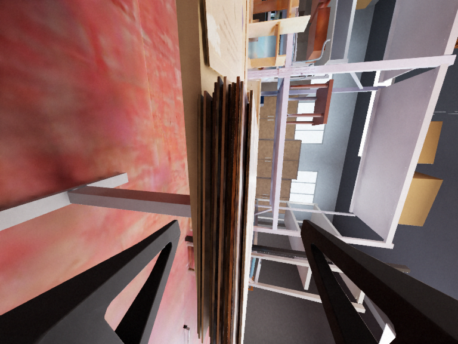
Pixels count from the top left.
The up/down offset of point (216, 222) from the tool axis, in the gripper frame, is 34 mm down.
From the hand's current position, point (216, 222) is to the left.
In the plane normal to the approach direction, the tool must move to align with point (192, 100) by 58 mm left and 84 mm up.
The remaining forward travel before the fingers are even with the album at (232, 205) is 28 mm.
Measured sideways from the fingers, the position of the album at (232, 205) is 5 mm left.
